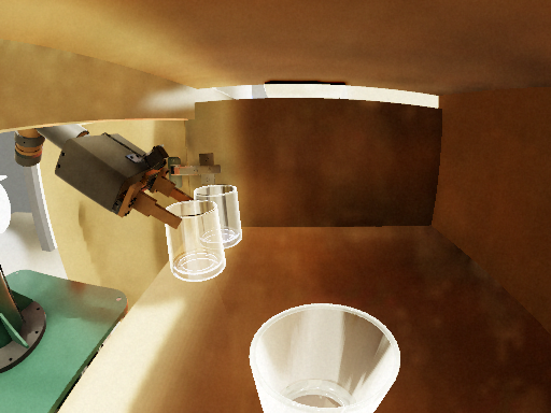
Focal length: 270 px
[INFO] the drinking glass at pixel column 199, row 231 depth (from camera) (cm): 31
[INFO] the spot at column 52, row 344 depth (from camera) (cm): 32
[INFO] the spot at column 94, row 239 depth (from camera) (cm): 59
[INFO] the spot at column 135, row 186 depth (from camera) (cm): 25
[INFO] the spot at column 381, row 250 depth (from camera) (cm): 40
[INFO] the spot at column 20, row 345 depth (from camera) (cm): 28
